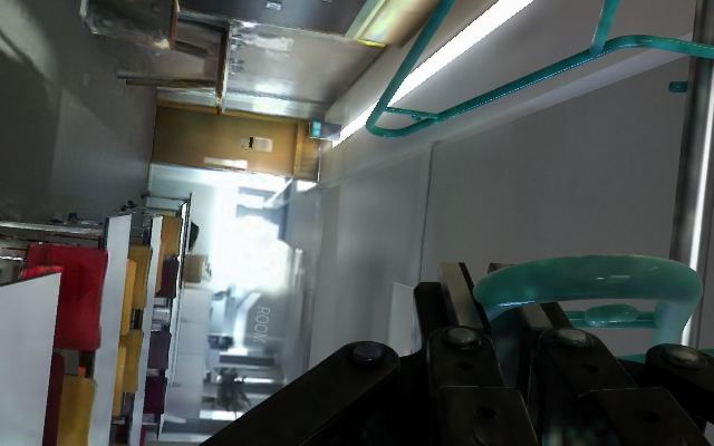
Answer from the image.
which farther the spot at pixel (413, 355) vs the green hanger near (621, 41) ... the green hanger near (621, 41)
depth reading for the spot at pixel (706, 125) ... 455 millimetres
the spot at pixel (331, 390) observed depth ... 107 millimetres
